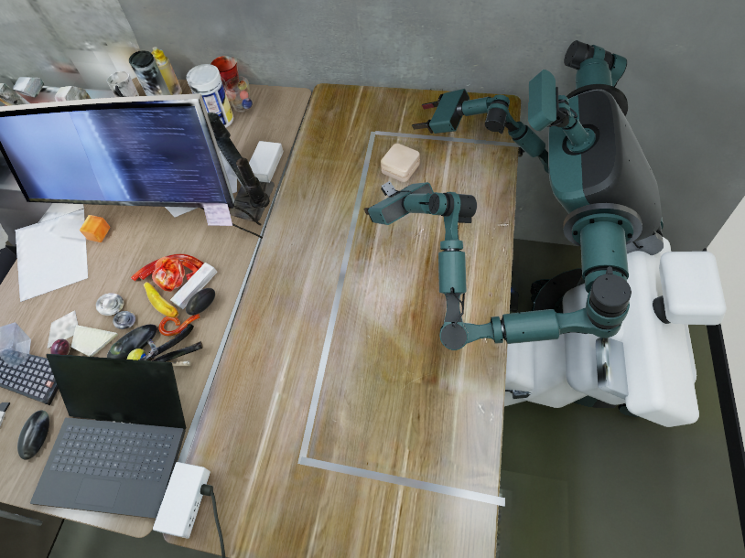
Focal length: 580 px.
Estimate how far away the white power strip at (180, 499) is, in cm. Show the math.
Actual span ~ 8.0 cm
Edge pixels: (164, 494), (199, 505)
Apparent span = sqrt((199 - 164)**2 + (505 - 494)**2) = 37 px
Distance = focal length * actual span / apparent span = 580 * 8.0 / 37 = 125.4 cm
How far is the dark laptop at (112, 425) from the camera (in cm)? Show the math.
Actual span ~ 35.4 cm
Edge pixels: (103, 513), (119, 358)
Apparent span = sqrt((119 - 103)**2 + (513 - 358)**2) = 156 px
Distance = focal length * actual span / apparent span = 580 * 35.4 / 156 = 131.6 cm
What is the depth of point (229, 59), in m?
2.11
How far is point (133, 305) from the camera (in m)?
1.67
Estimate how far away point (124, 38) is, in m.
2.14
